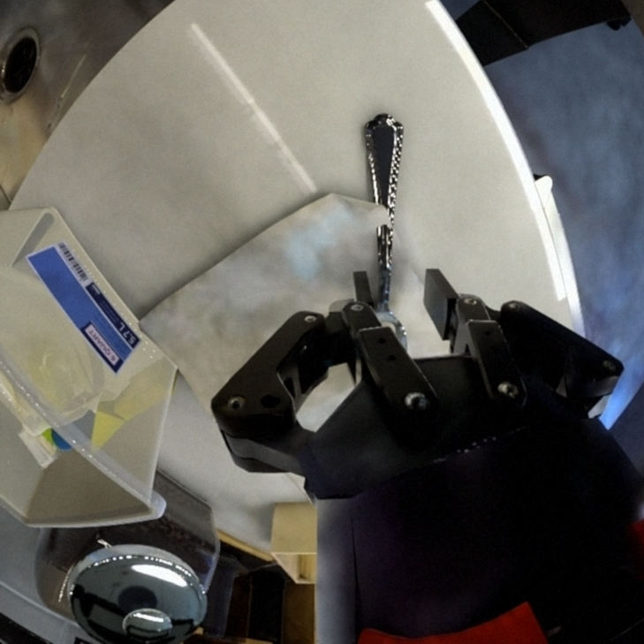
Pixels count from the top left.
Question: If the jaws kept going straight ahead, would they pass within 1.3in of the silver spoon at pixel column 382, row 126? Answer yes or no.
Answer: no

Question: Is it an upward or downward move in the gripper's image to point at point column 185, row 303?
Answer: down

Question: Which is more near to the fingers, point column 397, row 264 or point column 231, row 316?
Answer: point column 397, row 264

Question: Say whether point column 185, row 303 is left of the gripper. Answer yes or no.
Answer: yes

